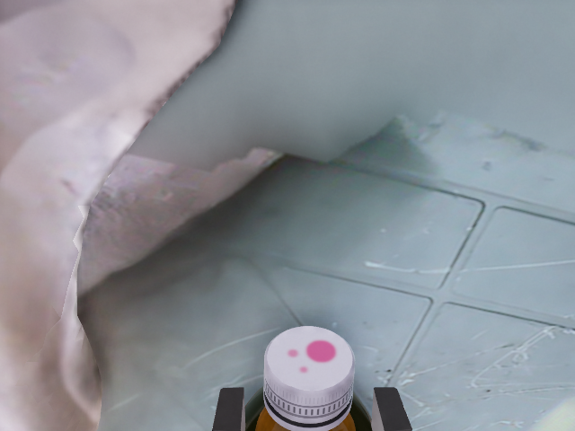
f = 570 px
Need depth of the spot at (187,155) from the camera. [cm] about 16.6 cm
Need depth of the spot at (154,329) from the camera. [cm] about 20.4 cm
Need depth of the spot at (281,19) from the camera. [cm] about 14.5 cm
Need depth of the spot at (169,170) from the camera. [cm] about 16.9 cm
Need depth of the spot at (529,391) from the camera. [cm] about 22.5 cm
